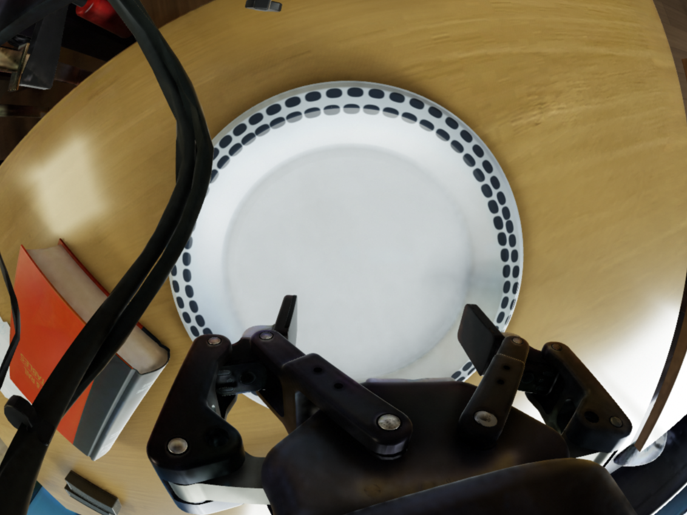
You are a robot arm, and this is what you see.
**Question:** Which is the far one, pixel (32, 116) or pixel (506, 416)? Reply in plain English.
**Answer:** Of pixel (32, 116) and pixel (506, 416), the one sitting further away is pixel (32, 116).

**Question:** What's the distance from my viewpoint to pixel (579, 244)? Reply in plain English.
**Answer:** The estimated depth of pixel (579, 244) from the camera is 21.4 cm.

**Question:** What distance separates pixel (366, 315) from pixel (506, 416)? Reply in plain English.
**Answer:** Taking depth into account, pixel (366, 315) and pixel (506, 416) are 16.2 cm apart.

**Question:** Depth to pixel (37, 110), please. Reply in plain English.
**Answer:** Pixel (37, 110) lies at roughly 25.4 cm from the camera.

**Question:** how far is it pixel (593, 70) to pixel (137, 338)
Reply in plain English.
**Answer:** Pixel (137, 338) lies at a distance from pixel (593, 70) of about 46.4 cm.

